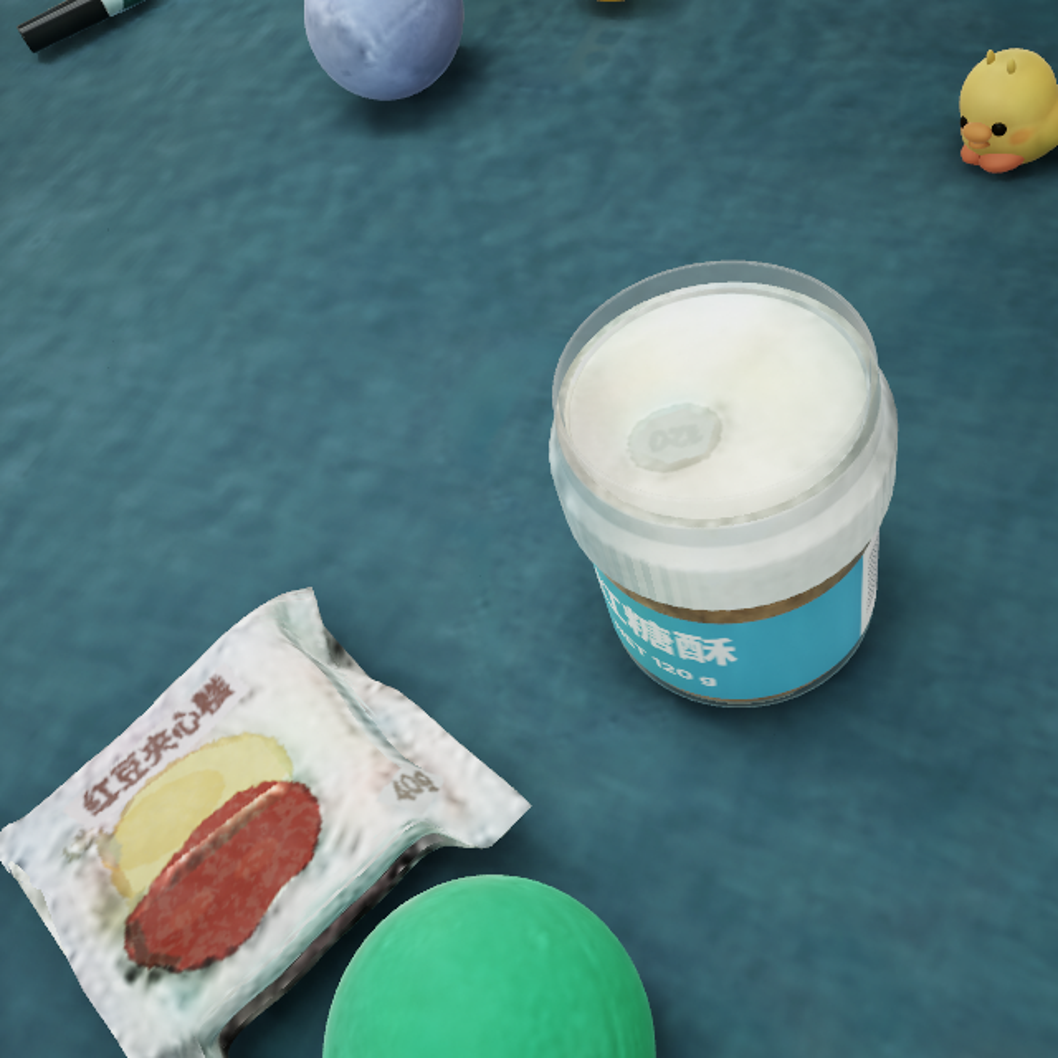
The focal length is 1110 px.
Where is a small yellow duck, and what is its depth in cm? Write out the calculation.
Pixel: (1024, 86)
Edges: (1009, 49), (1009, 170)
Size in the image = 170 - 49 = 121 px
Actual size ~ 3.6 cm
Distance from the camera = focal length * actual size / size in the image = 1110 * 3.6 / 121 = 33.0 cm
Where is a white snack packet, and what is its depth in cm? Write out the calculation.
Pixel: (291, 776)
Edges: (149, 707), (336, 940)
Size in the image = sqrt((336 - 149)**2 + (940 - 707)**2) = 299 px
Actual size ~ 7.5 cm
Distance from the camera = focal length * actual size / size in the image = 1110 * 7.5 / 299 = 27.8 cm
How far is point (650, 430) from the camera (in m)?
0.229
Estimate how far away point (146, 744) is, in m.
0.276
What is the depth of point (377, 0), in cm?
41.3
